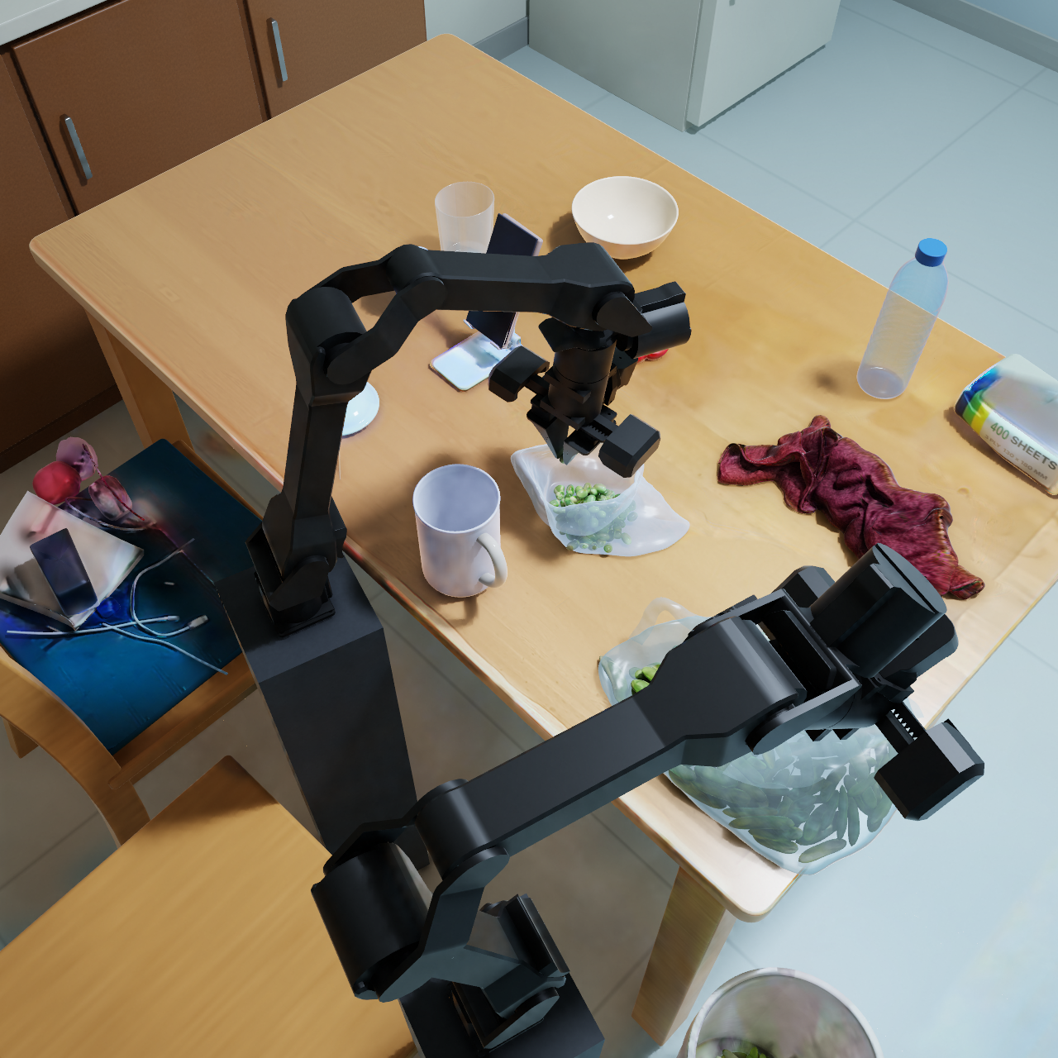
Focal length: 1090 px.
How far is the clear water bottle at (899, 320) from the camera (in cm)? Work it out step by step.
True size ≈ 6.3 cm
Edge pixels: (879, 312), (929, 334)
Apparent size = sqrt((929 - 879)^2 + (334 - 312)^2) = 55 px
Depth = focal length * true size / apparent size = 1090 * 6.3 / 55 = 124.9 cm
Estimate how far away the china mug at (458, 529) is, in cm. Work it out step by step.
True size ≈ 14.5 cm
Edge pixels: (452, 464), (465, 596)
Apparent size = sqrt((465 - 452)^2 + (596 - 464)^2) = 133 px
Depth = focal length * true size / apparent size = 1090 * 14.5 / 133 = 118.8 cm
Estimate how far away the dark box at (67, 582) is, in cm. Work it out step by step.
True size ≈ 11.6 cm
Edge pixels: (47, 536), (81, 612)
Apparent size = sqrt((81 - 47)^2 + (612 - 536)^2) = 83 px
Depth = focal length * true size / apparent size = 1090 * 11.6 / 83 = 152.3 cm
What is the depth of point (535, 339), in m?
1.41
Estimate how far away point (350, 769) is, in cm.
137.0
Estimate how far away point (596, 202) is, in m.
1.52
